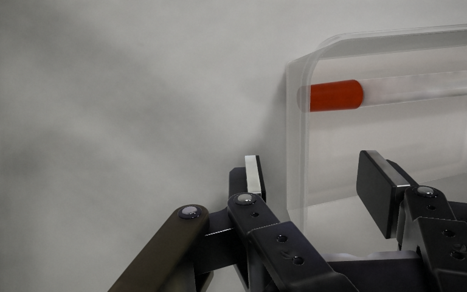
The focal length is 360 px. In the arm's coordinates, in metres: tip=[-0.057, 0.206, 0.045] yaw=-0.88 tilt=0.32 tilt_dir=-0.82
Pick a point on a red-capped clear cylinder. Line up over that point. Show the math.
Red-capped clear cylinder: at (348, 89)
Going straight down, the gripper lands at: (298, 162)
Gap right in the image ≈ 0.033 m
Gap up in the image ≈ 0.031 m
Image right, in the arm's axes = (cos(yaw), sin(yaw)) = (cos(-0.88), sin(-0.88)) = (0.637, -0.771)
Image up, in the arm's axes = (-sin(yaw), cos(yaw)) = (0.771, 0.637)
Move = gap right × image right + gap up × image up = 0.033 × (0.637, -0.771) + 0.031 × (0.771, 0.637) = (0.045, -0.006) m
Goal = tip + move = (-0.057, 0.206) + (0.045, -0.006) = (-0.012, 0.200) m
Length of the move = √(0.045² + (-0.006)²) = 0.045 m
Lined up before moving (within 0.02 m)? 0.045 ≥ 0.02, so no
